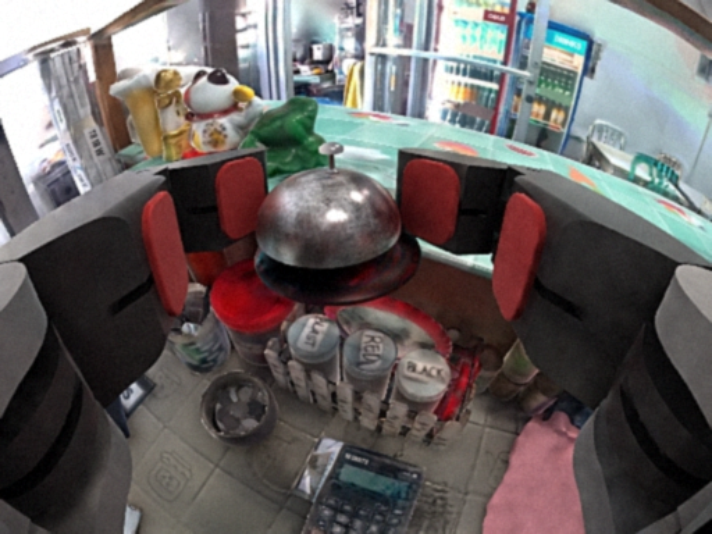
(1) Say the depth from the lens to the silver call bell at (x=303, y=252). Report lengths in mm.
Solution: 110 mm
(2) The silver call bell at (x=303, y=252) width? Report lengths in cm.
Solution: 6.3 cm
